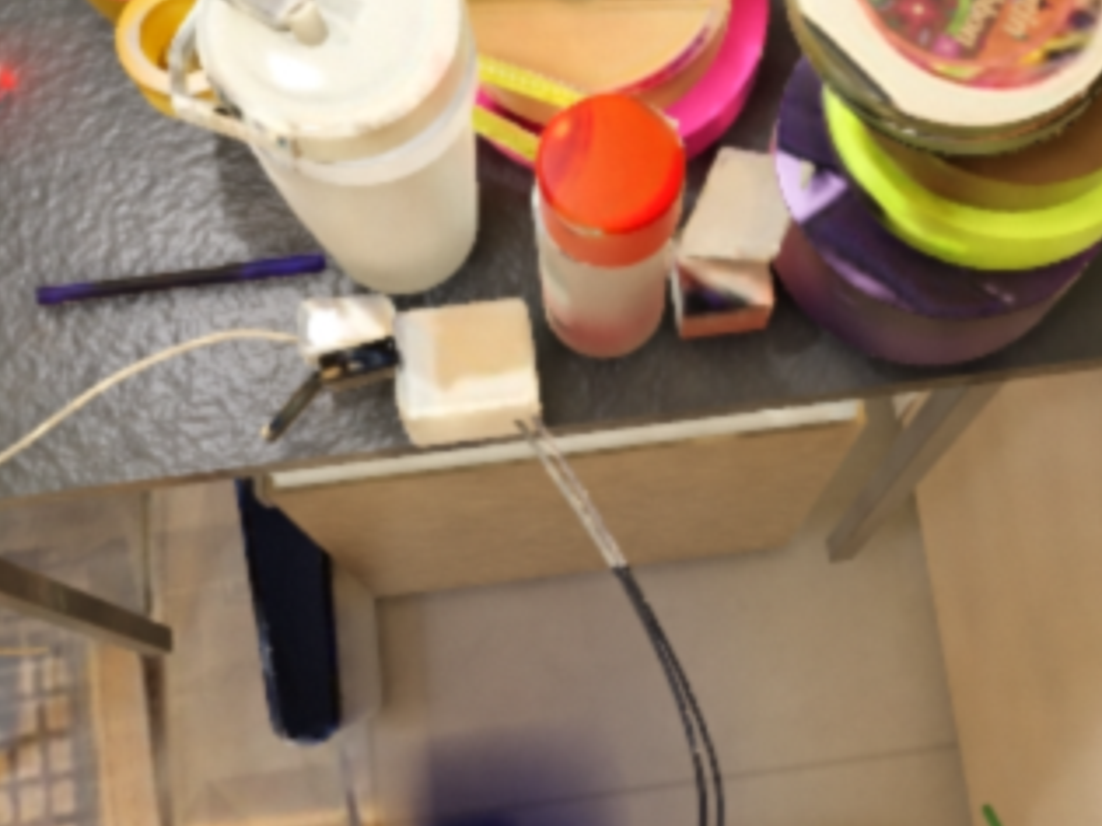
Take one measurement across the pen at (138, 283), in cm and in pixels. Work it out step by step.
Actual size: about 13.0 cm
Opposite edges: (35, 296), (324, 262)
Size in the image = sqrt((324 - 35)^2 + (296 - 262)^2) = 291 px
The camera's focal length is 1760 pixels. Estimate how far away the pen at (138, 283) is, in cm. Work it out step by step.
Distance = focal length * actual size / size in the image = 1760 * 13.0 / 291 = 78.6 cm
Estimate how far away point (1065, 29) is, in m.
0.650
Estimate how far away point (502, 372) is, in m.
0.758
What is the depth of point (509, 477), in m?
1.182
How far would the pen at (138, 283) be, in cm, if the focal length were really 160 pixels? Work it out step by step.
Distance = focal length * actual size / size in the image = 160 * 13.0 / 291 = 7.1 cm
